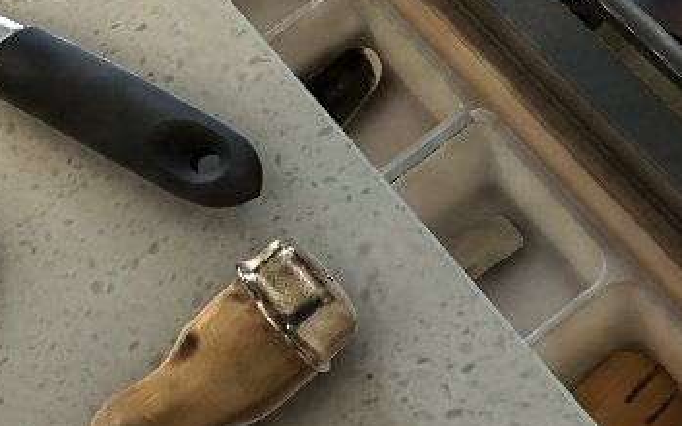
Operator: Who is nearer to the camera, point column 572, row 142 or the wooden handled ice pick @ column 185, row 411?
[A] point column 572, row 142
[B] the wooden handled ice pick @ column 185, row 411
Robot: [B]
Operator: Tell me the distance from the viewpoint to point column 64, row 250.
[A] 82cm
[B] 44cm
Robot: [B]
Operator: So how far away from us is point column 64, row 312 in this picture?
[A] 43cm
[B] 61cm
Robot: [A]
Operator: Does point column 535, row 399 sit beyond the 53cm mark from the camera?
[A] Yes
[B] No
Robot: [B]
Operator: Give the 3D distance separating point column 4, row 33 and the wooden handled ice pick @ column 185, row 411.
[A] 17cm
[B] 28cm
[C] 6cm
[D] 11cm
Robot: [A]
Operator: Depth of point column 276, row 72 from the viewer?
[A] 136cm
[B] 64cm
[C] 94cm
[D] 44cm
Robot: [D]
